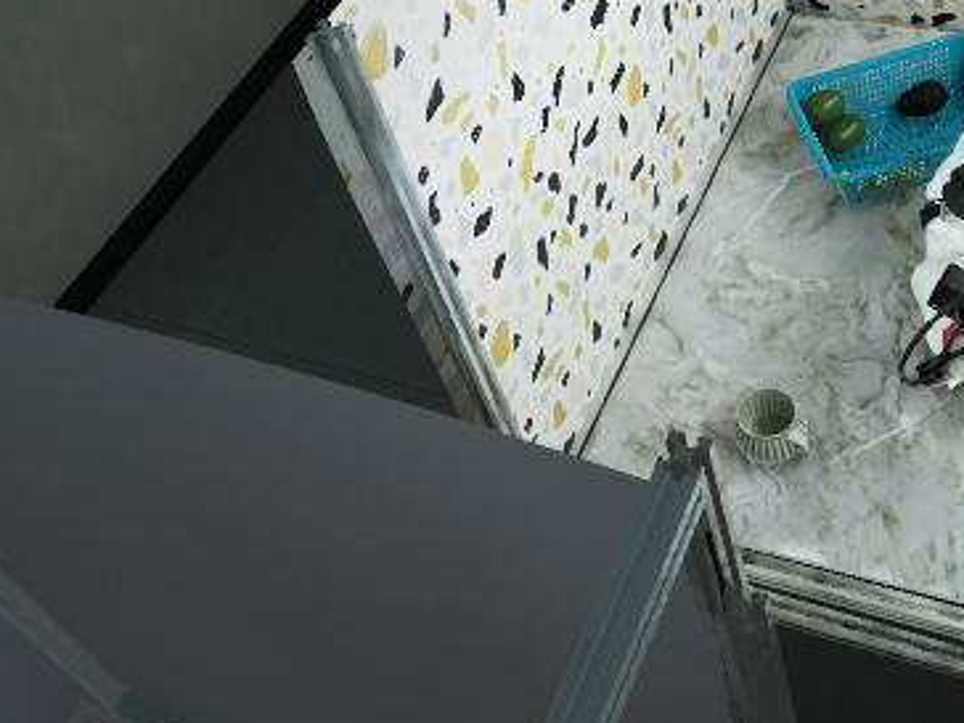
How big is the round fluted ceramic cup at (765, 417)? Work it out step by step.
Real span: about 10.8 cm
Edge pixels: (754, 391), (783, 460)
Span in the image = sqrt((783 - 754)^2 + (460 - 391)^2) = 75 px
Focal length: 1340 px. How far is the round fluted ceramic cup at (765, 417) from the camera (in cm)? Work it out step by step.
Depth = focal length * real span / span in the image = 1340 * 10.8 / 75 = 193.0 cm
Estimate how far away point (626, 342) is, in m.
2.148
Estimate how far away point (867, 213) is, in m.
2.232
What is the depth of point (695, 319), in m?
2.142
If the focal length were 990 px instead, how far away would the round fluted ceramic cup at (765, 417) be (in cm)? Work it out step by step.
Depth = focal length * real span / span in the image = 990 * 10.8 / 75 = 142.6 cm
